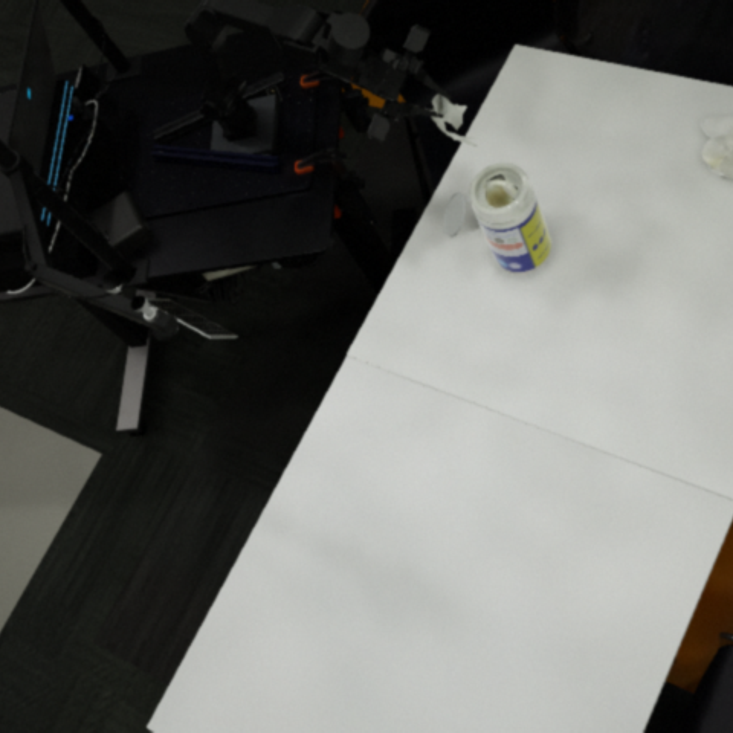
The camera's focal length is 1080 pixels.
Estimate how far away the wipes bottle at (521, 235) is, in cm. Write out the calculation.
Physical span ≈ 10.9 cm
Edge pixels: (490, 249), (546, 225)
Apparent span = √((546 − 490)² + (249 − 225)²) = 61 px
Distance from the camera = focal length × physical span / apparent span = 1080 × 10.9 / 61 = 193.0 cm
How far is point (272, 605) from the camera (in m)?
1.900
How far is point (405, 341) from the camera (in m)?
2.036
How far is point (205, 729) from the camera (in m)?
1.845
